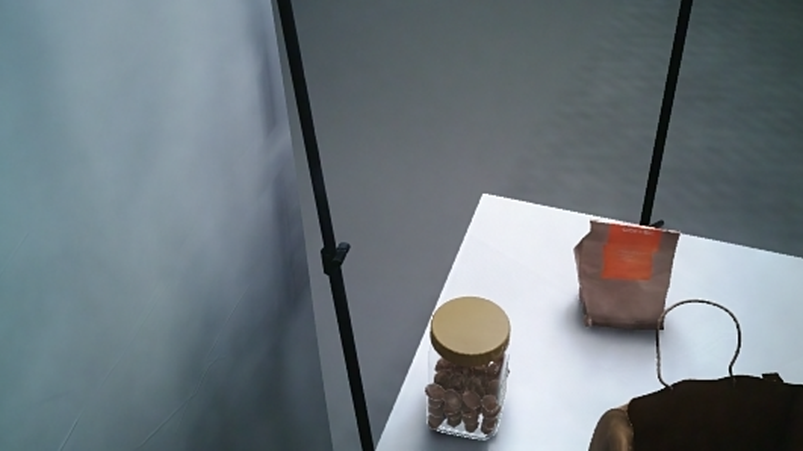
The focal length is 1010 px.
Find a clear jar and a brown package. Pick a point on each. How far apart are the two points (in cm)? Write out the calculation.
Clear jar: at (463, 403), depth ≈ 119.7 cm
Brown package: at (632, 276), depth ≈ 133.9 cm
Offset across the image ≈ 26.1 cm
Depth offset = 133.9 − 119.7 = 14.2 cm
Distance = √(offset across the image² + depth offset²) = √(26.1² + 14.2²) = 29.7 cm
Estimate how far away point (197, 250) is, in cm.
127.7
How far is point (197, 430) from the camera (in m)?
1.392
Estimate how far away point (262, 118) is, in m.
1.380
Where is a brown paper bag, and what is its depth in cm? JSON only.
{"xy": [758, 410], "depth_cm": 103.5}
